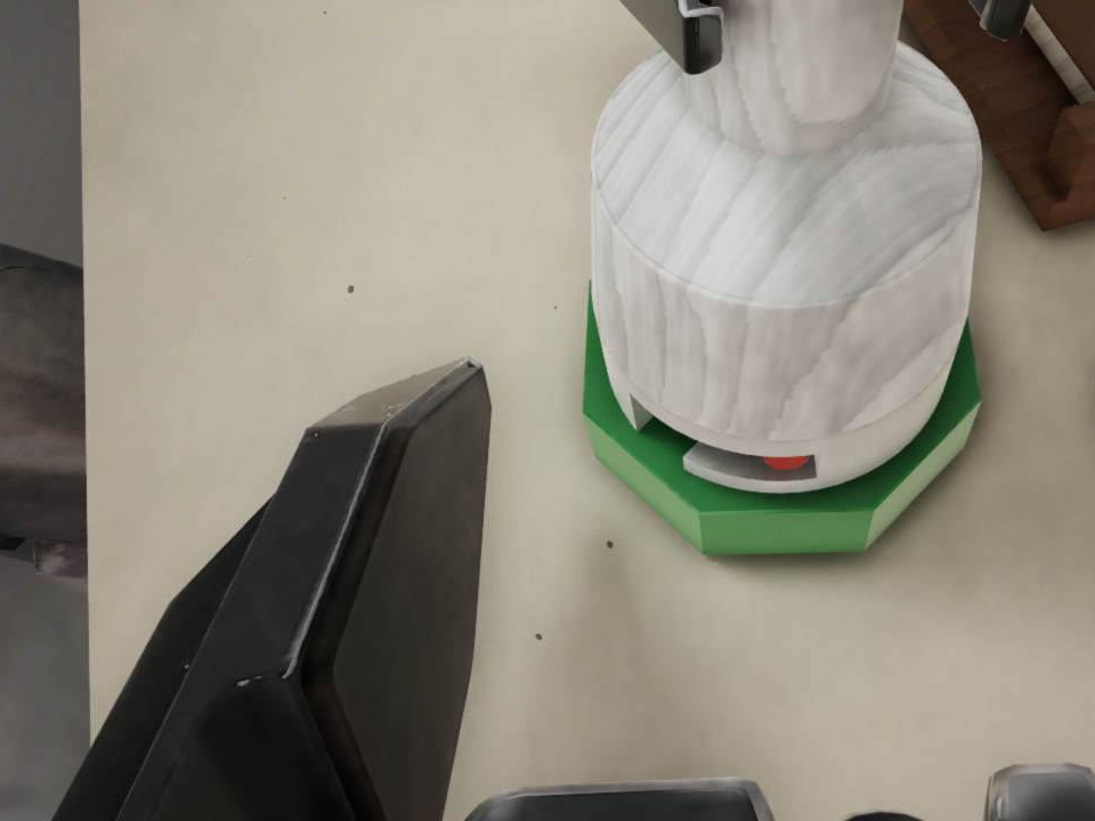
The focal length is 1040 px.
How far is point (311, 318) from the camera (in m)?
0.143
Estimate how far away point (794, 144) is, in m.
0.082
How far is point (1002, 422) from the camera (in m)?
0.129
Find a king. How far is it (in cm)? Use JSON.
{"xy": [724, 226], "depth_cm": 8.5}
